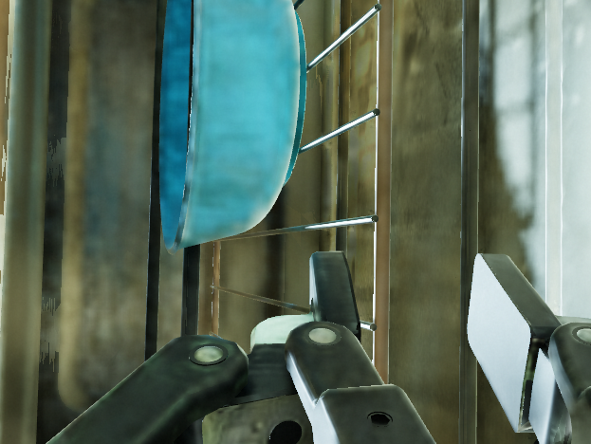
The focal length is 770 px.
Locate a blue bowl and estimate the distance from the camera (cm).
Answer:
(242, 139), 23.3 cm

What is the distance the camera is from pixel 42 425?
1.387 feet

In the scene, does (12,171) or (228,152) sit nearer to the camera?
(12,171)

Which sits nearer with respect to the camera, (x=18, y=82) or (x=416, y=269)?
(x=18, y=82)

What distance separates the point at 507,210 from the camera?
11.15 inches

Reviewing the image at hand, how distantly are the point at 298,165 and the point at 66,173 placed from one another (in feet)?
0.449

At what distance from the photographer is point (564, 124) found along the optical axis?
0.243 meters

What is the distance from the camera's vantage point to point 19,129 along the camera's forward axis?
7.84 inches

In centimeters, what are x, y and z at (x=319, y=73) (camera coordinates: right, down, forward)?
(1.5, -9.3, 47.8)

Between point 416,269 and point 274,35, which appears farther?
point 416,269

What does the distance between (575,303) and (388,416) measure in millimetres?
159

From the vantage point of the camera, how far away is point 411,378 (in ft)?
1.165

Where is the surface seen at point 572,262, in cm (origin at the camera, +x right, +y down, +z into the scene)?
(8.6, 1.2, 23.7)

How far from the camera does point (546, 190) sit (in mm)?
260

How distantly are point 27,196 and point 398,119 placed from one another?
196 millimetres

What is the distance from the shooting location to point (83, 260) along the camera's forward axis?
44.1 cm

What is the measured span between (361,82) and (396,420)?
35.0cm

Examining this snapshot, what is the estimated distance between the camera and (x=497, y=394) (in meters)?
0.152
